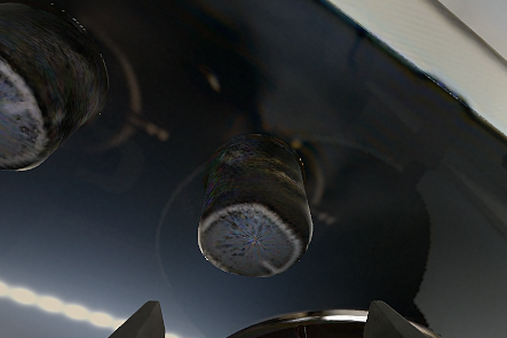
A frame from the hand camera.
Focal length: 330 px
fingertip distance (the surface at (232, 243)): 0.037 m
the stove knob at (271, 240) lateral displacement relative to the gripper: right by 0.004 m
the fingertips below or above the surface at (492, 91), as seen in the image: below
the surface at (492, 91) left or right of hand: right
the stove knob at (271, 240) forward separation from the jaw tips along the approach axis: 0.035 m
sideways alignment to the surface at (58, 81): left by 0.061 m
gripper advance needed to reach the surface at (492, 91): 0.073 m
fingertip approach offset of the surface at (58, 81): 0.040 m
